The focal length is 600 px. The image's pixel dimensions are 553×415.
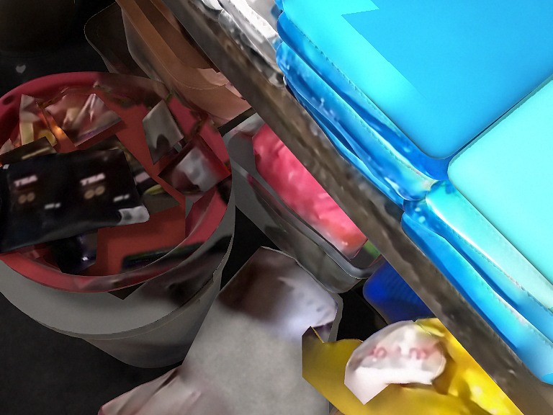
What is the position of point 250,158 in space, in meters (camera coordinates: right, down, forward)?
(-0.043, -0.080, 0.987)

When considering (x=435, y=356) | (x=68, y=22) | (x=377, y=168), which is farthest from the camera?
(x=68, y=22)

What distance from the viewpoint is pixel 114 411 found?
955 millimetres

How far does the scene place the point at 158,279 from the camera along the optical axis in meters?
0.78

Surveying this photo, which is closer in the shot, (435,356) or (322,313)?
(435,356)

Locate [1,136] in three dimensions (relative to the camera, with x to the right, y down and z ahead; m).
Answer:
(-0.352, -0.091, 0.765)

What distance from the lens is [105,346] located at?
0.96 metres

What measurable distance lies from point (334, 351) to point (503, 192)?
0.45m

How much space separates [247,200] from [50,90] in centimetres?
33.1

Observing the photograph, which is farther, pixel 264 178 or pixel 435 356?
pixel 264 178

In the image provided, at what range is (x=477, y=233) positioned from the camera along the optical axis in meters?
0.43

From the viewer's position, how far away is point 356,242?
2.723 ft

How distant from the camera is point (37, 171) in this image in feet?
2.34

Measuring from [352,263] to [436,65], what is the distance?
622 millimetres

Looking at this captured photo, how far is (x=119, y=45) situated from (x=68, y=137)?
32.3 centimetres

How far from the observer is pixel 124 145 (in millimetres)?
785

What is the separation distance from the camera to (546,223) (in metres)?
0.39
